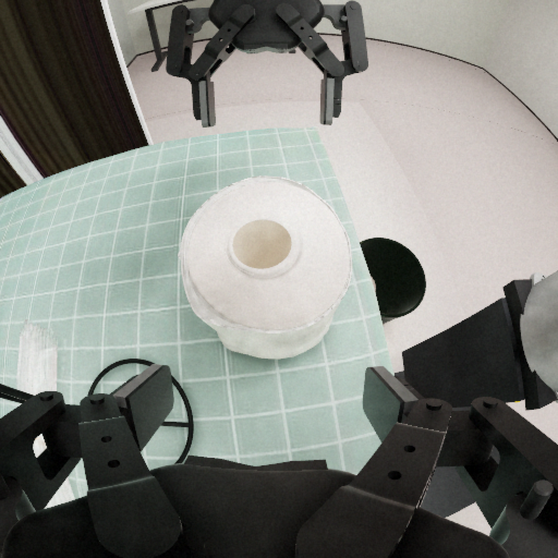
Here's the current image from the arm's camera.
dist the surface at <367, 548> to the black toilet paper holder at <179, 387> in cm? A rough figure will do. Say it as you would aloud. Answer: twenty-five centimetres
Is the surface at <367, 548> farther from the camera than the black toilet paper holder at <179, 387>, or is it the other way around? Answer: the black toilet paper holder at <179, 387>
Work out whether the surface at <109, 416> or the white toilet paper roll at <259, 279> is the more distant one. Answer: the white toilet paper roll at <259, 279>
